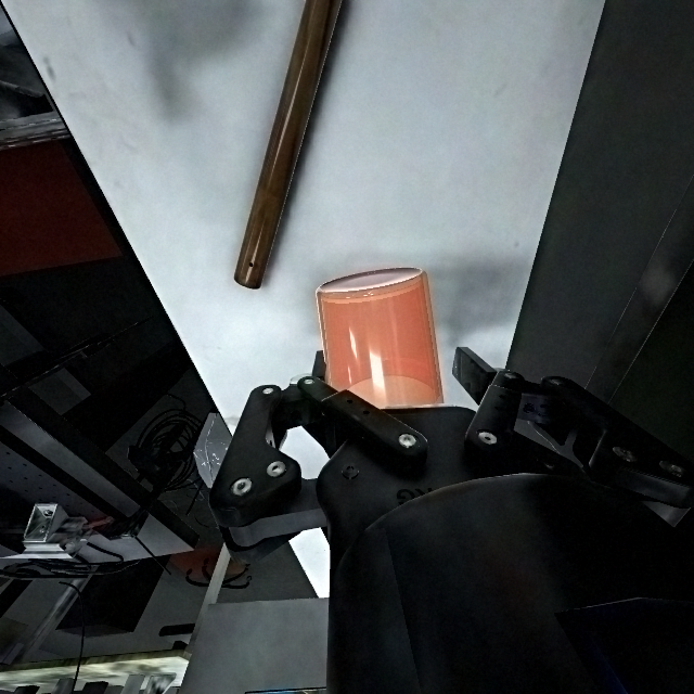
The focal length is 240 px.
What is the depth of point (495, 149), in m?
0.126
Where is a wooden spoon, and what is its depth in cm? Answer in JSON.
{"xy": [277, 151], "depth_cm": 11.3}
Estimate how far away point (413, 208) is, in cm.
13.8
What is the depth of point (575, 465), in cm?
7.3
